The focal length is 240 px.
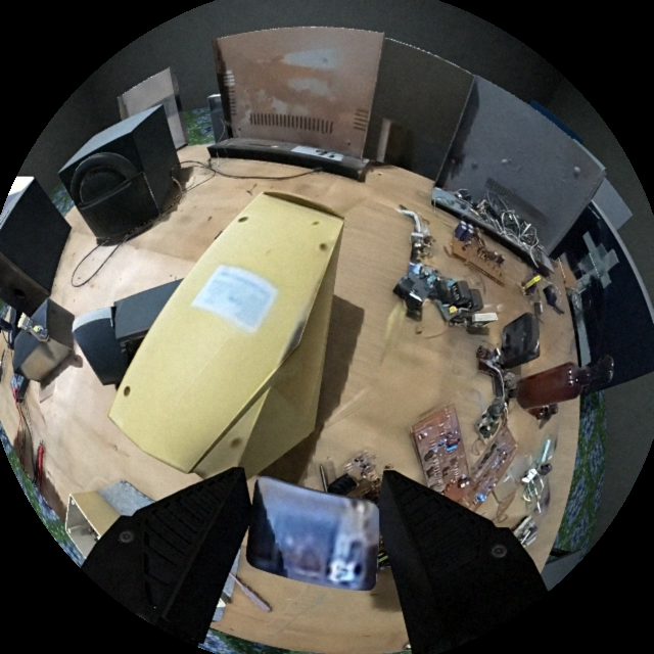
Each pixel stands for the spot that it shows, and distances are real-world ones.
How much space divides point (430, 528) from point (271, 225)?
23.1 centimetres

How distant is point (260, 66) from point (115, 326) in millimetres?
630

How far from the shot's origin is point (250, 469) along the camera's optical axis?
14.7 centimetres

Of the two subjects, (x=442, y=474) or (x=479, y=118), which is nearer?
(x=442, y=474)

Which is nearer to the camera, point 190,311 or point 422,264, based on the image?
point 190,311

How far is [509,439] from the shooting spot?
0.291m

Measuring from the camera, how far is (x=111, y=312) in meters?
0.210

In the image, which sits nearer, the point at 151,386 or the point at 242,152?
the point at 151,386

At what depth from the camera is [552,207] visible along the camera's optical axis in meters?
0.372

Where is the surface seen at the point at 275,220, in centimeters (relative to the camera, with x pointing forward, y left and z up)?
(20.6, 4.9, 10.1)

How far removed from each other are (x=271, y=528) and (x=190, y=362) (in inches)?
4.55

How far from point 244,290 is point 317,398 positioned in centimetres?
15.3

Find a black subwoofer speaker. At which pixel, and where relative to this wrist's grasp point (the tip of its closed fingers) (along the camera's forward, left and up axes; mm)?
[138, 158], offset (188, 351, 384)

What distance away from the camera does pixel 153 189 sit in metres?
0.348

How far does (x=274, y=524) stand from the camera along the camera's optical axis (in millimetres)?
71

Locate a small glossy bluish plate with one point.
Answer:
[293,548]

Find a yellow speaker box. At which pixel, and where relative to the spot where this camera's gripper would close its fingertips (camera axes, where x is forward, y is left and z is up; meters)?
(237, 401), offset (0.062, 0.053, 0.019)

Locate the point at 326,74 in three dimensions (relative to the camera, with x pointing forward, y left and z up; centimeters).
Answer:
(31.5, 0.1, 56.6)

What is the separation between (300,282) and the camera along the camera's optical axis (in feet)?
0.590

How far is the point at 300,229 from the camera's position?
0.663 feet

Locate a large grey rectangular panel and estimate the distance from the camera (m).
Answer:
(508, 145), 0.323 m
